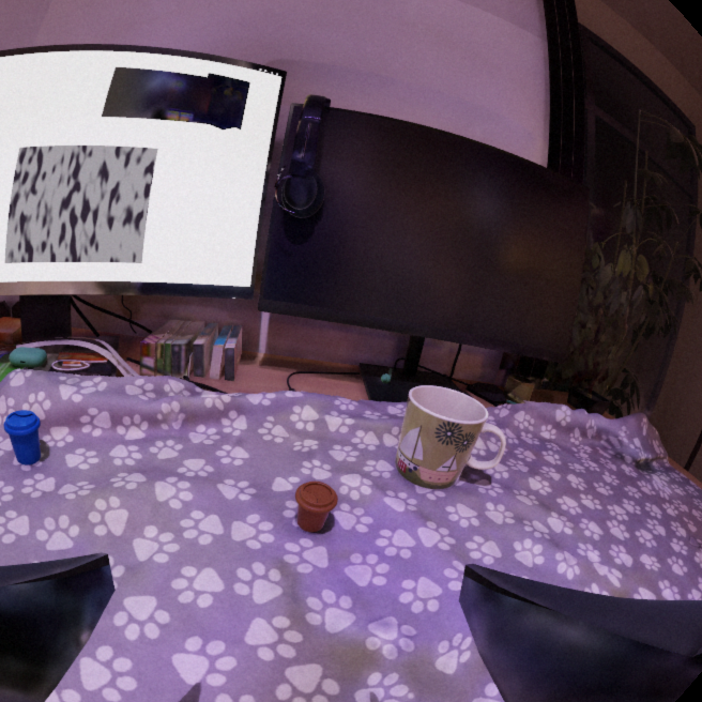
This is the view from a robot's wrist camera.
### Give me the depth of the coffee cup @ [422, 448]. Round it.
Maybe 32 cm.

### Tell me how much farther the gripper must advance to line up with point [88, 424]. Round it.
26 cm forward.

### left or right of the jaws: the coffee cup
Easy: right.

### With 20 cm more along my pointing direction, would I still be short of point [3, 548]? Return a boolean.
false

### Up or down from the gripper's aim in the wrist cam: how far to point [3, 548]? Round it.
You need 8 cm down.

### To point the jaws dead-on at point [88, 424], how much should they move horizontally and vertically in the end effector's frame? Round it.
Jog 23 cm to the left and 0 cm up.

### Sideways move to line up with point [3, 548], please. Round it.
21 cm to the left or so.

